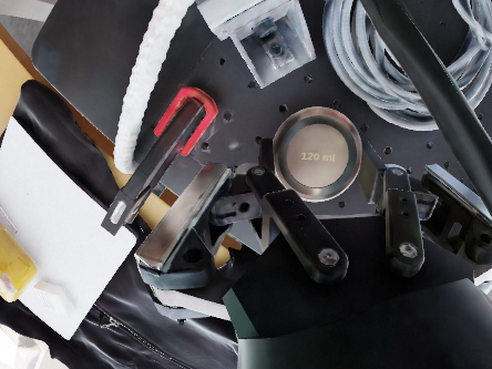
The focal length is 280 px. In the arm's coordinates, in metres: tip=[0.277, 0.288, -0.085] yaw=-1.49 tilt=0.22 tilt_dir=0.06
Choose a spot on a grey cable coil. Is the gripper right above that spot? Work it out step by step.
Grey cable coil: at (479, 64)
Where the gripper would land: (309, 145)
Gap right in the image ≈ 0.116 m
Gap up in the image ≈ 0.065 m
Image right, in the arm's axes = (cos(yaw), sin(yaw)) = (cos(-1.49), sin(-1.49)) = (0.081, -0.997)
Image up, in the arm's axes = (-sin(yaw), cos(yaw)) = (0.997, 0.081)
Move = gap right · image right + gap up · image up = 0.116 · (0.081, -0.997) + 0.065 · (0.997, 0.081) = (0.074, -0.110) m
Goal = tip + move = (0.277, 0.288) + (0.074, -0.110) = (0.351, 0.178) m
Length of the move = √(0.074² + (-0.110)²) = 0.133 m
Lined up (within 0.02 m)? 0.133 ≥ 0.02, so no
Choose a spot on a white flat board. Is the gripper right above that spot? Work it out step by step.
White flat board: at (48, 204)
Where the gripper would land: (309, 145)
Gap right in the image ≈ -0.266 m
Gap up in the image ≈ -0.081 m
Image right, in the arm's axes = (cos(yaw), sin(yaw)) = (cos(-1.49), sin(-1.49)) = (0.081, -0.997)
Image up, in the arm's axes = (-sin(yaw), cos(yaw)) = (0.997, 0.081)
Move = gap right · image right + gap up · image up = -0.266 · (0.081, -0.997) + (-0.081) · (0.997, 0.081) = (-0.102, 0.259) m
Goal = tip + move = (0.277, 0.288) + (-0.102, 0.259) = (0.175, 0.547) m
Length of the move = √((-0.102)² + 0.259²) = 0.278 m
Lined up (within 0.02 m)? 0.278 ≥ 0.02, so no
